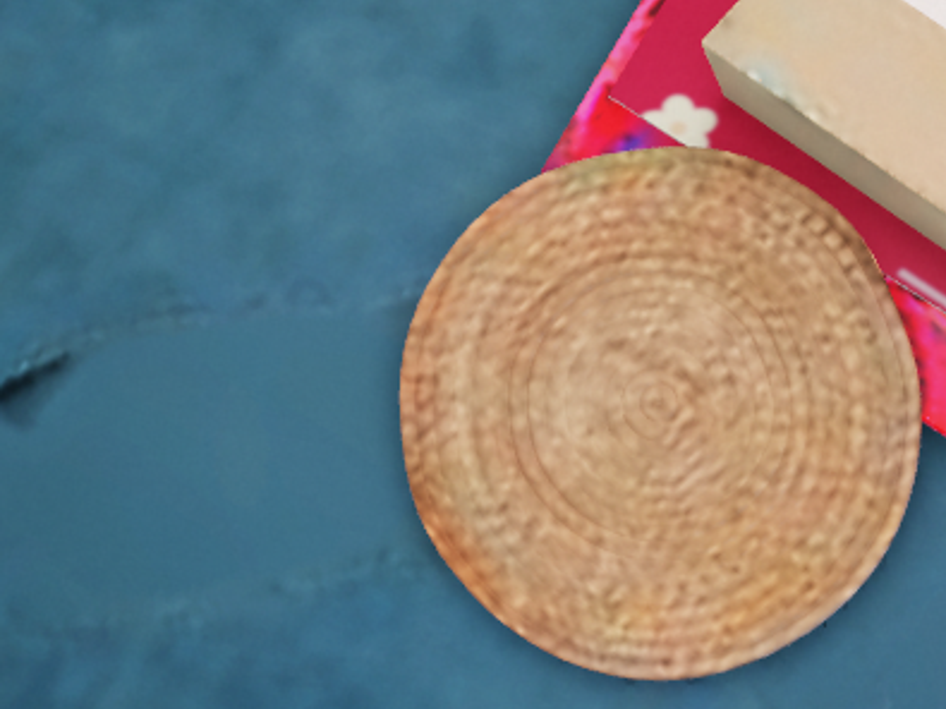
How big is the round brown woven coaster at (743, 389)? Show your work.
True size ≈ 15.7 cm
Edges: (575, 163), (743, 665)
Size in the image = √((743 - 575)² + (665 - 163)²) = 529 px
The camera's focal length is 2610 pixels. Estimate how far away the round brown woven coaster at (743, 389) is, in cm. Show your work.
Depth = focal length × true size / size in the image = 2610 × 15.7 / 529 = 77.5 cm
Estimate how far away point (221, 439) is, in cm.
78.8
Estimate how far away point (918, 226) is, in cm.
76.2
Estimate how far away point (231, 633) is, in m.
0.775
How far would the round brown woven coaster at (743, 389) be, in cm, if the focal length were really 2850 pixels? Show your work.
Depth = focal length × true size / size in the image = 2850 × 15.7 / 529 = 84.6 cm
